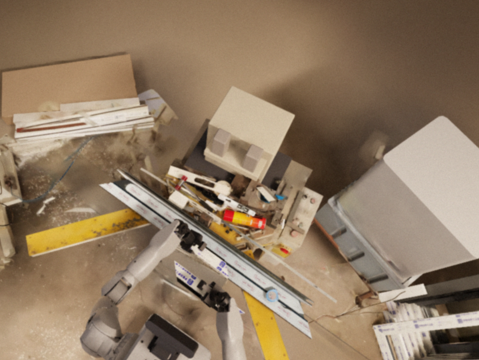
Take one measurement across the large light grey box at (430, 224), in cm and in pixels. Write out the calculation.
Real span: about 60.3 cm
Edge pixels: (379, 159), (460, 262)
Span in the image = sqrt((460 - 379)^2 + (262 - 159)^2) = 131 px
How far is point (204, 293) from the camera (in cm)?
192.0
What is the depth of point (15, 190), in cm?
301.7
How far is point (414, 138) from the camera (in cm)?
189.4
